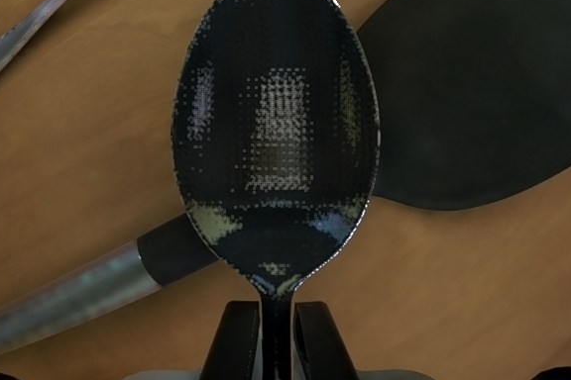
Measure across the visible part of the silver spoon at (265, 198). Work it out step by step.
Real span ~ 3.9 cm
Endpoints: (181, 198), (369, 198)
Span in the image = 369 - 181 = 188 px
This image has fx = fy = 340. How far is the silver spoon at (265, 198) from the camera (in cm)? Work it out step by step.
Distance from the camera = focal length * real span / span in the image = 340 * 3.9 / 188 = 7.1 cm
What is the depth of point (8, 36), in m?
0.124
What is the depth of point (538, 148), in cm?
9.3
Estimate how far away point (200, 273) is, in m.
0.116
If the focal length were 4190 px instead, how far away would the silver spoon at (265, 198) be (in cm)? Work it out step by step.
Distance from the camera = focal length * real span / span in the image = 4190 * 3.9 / 188 = 86.9 cm
